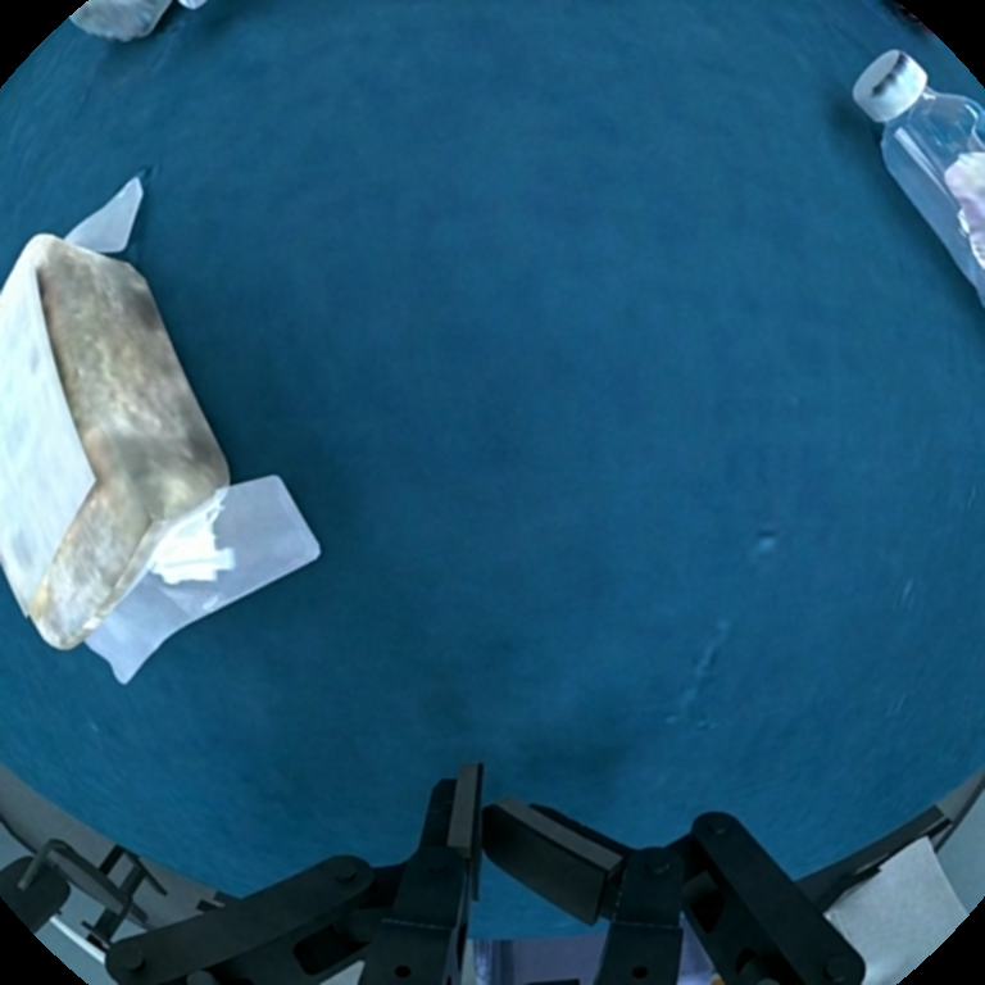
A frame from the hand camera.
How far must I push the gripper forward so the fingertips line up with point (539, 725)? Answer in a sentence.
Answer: The forward offset of point (539, 725) from the gripper's fingertips along the tool axis is 2.1 centimeters.
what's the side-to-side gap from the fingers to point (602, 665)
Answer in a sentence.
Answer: With respect to the gripper tips, the lateral displacement of point (602, 665) is 3.4 centimeters to the right.
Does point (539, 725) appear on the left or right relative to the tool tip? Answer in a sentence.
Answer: Horizontally, point (539, 725) is offset from the gripper to the right.
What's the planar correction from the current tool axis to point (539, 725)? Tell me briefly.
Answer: You'd move 1.6 centimeters to the right and 1.4 centimeters up.
